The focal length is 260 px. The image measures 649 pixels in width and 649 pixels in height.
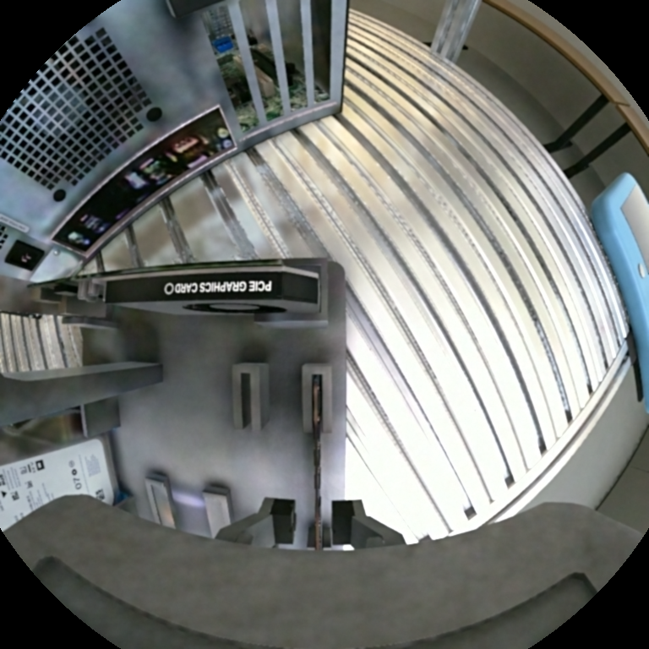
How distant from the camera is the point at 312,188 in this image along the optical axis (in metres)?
0.170

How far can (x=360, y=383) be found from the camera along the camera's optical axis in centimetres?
15.7

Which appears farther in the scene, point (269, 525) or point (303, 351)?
point (303, 351)

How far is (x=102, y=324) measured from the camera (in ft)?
0.437

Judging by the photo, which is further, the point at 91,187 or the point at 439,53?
the point at 439,53

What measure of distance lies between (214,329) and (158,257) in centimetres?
7.8

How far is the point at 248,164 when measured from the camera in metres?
0.171

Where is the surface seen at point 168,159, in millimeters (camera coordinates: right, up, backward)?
(-110, 117, -138)

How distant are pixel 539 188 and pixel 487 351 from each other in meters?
0.179

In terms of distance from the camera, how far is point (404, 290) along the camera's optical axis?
161 mm

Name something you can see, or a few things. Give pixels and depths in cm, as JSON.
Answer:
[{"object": "graphics card", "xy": [195, 289], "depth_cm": 7.5}, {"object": "ram", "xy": [317, 516], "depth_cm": 11.1}]

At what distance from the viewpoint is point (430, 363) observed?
6.16 inches

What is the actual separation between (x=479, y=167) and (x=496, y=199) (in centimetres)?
3.5

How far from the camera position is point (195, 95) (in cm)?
10.2

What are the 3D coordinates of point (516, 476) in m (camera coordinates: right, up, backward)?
(0.153, -0.121, -0.146)

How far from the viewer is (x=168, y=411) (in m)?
0.145

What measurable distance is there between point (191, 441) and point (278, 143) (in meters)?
0.228

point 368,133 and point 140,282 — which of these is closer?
point 140,282
